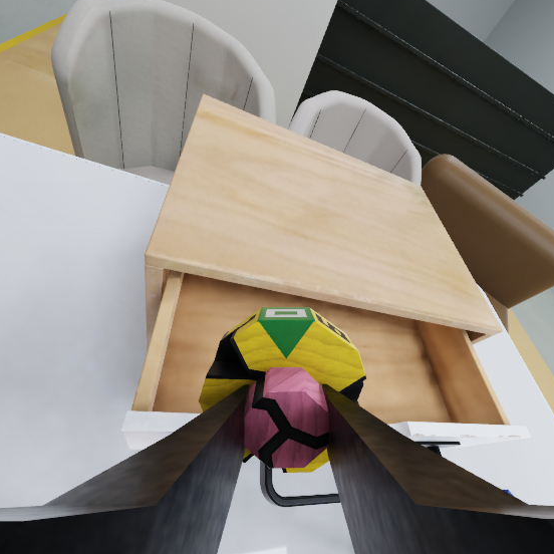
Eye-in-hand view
From where the picture was taken, the surface at x=518, y=260 is about 1.039 m away.
Given the surface at x=162, y=19 and the surface at x=309, y=236, the farther one from the lens is the surface at x=162, y=19.
The yellow wheel at pixel x=274, y=367 sits 0.092 m from the camera.
